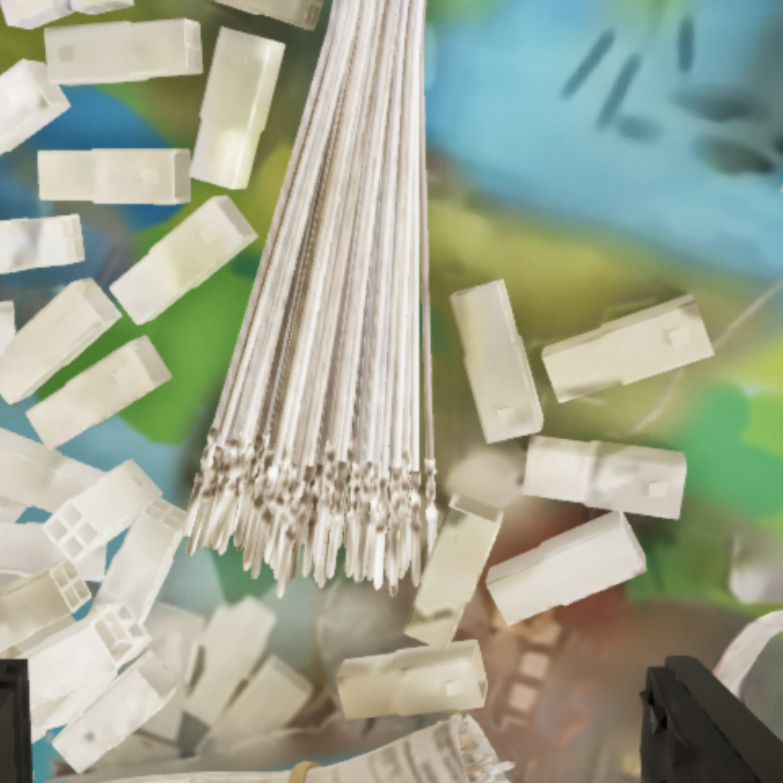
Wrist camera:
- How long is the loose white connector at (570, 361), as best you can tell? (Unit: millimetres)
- 26 mm
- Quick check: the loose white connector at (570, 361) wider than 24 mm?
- No
